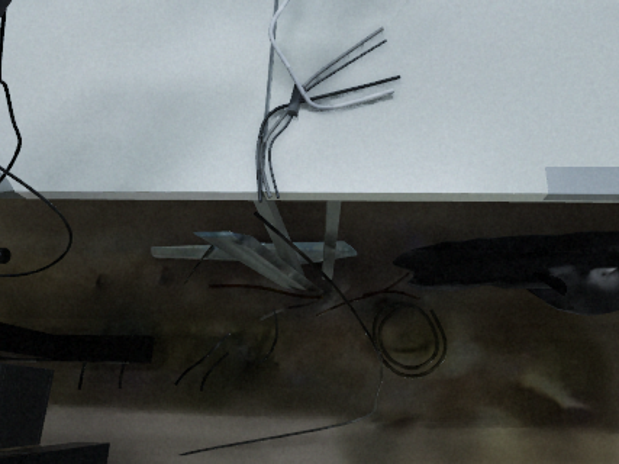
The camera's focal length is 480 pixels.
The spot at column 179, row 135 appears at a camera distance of 632 mm.
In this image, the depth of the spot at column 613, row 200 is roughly 570 mm.
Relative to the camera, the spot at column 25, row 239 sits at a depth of 1409 mm.
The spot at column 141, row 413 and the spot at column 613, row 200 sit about 1127 mm from each other.
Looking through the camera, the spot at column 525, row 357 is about 1176 mm away.
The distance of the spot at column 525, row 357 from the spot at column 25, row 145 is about 1133 mm.
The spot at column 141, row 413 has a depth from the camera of 1214 mm.
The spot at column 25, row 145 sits 648 mm from the camera.
